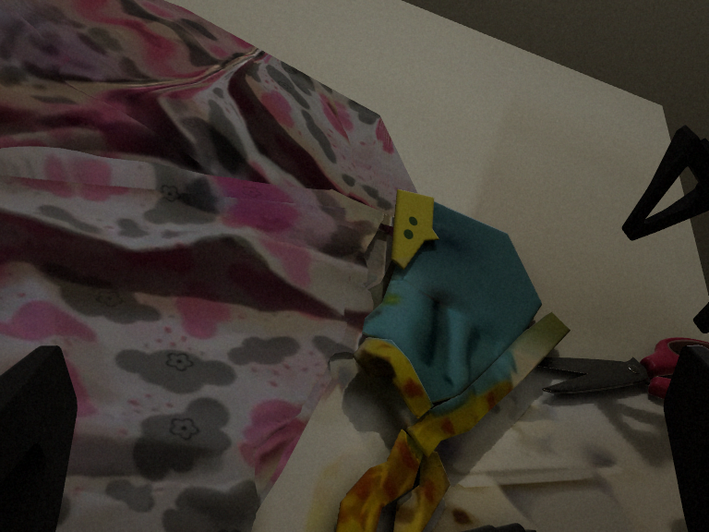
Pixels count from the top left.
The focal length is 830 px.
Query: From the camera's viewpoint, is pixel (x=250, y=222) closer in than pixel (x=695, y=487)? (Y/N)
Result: N
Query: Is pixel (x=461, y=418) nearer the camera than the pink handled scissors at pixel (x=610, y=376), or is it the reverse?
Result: Pixel (x=461, y=418) sits closer.
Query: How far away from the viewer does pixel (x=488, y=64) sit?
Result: About 120.5 cm.
